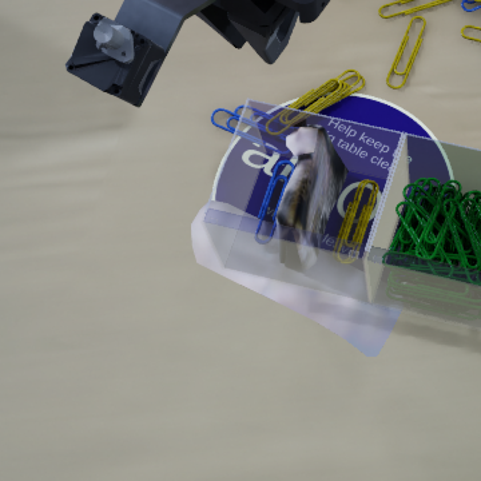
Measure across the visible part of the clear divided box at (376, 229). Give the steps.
Real span ≈ 8.8 cm
Edges: (359, 302), (400, 132)
Span in the image = √((400 − 359)² + (302 − 132)²) = 175 px
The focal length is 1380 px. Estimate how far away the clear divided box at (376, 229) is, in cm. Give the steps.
Depth = focal length × real span ÷ span in the image = 1380 × 8.8 ÷ 175 = 69.4 cm
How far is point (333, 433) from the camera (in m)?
0.673
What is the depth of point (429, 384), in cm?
68.2
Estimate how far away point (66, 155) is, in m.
0.750
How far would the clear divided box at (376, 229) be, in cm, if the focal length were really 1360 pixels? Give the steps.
Depth = focal length × real span ÷ span in the image = 1360 × 8.8 ÷ 175 = 68.4 cm
